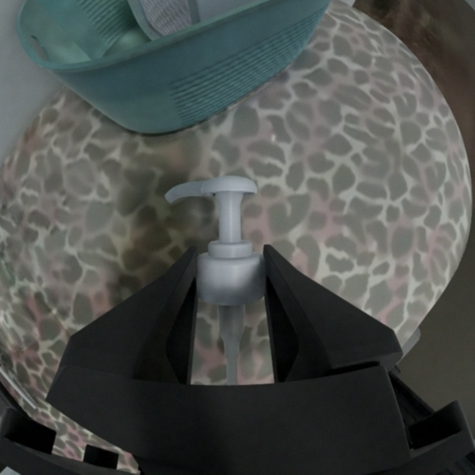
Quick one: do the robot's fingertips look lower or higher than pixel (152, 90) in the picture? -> The robot's fingertips are lower in the picture.
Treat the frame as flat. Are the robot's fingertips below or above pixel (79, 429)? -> The robot's fingertips appear above pixel (79, 429) in the frame.
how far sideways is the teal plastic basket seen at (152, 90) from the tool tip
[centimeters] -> 3.6 centimeters left, roughly.
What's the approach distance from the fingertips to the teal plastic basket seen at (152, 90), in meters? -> Approx. 0.027 meters.
